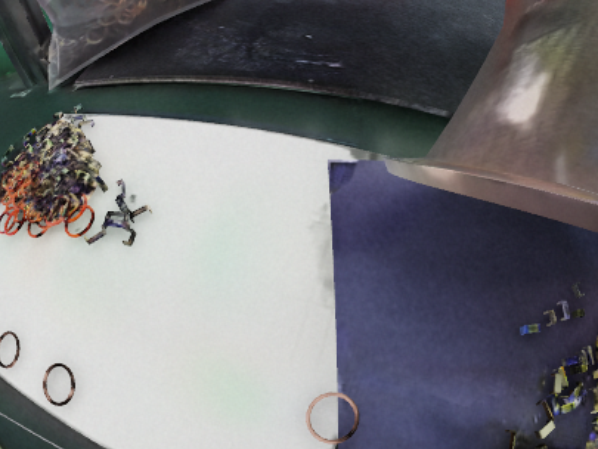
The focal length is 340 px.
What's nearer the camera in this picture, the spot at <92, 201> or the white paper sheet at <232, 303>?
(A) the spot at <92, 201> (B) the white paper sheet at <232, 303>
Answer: B
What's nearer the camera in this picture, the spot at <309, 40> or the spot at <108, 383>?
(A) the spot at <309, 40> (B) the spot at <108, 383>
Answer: B
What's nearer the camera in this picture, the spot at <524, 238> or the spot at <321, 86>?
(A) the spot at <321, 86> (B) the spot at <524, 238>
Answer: B
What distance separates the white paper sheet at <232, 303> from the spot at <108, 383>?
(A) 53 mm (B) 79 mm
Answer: B
